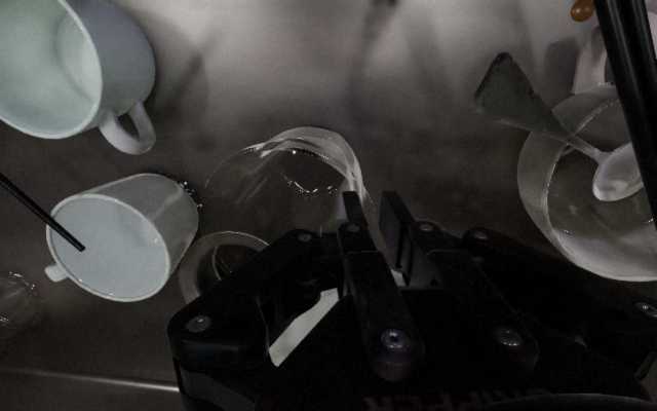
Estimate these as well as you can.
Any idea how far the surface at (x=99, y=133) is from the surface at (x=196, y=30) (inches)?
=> Roughly 4.9 inches in a straight line.
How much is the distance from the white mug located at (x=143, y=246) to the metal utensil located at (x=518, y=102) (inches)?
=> Straight line: 9.5 inches.
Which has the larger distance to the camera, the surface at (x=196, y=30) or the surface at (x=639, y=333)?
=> Farther: the surface at (x=196, y=30)
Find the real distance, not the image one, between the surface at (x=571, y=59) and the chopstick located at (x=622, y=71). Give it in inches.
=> About 3.4 inches, straight-line.
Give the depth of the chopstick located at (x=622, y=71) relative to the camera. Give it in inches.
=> It's roughly 5.9 inches from the lens.
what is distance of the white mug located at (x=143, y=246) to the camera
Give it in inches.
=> It's 9.4 inches away.
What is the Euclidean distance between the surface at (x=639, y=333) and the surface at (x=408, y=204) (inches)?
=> About 7.8 inches apart.
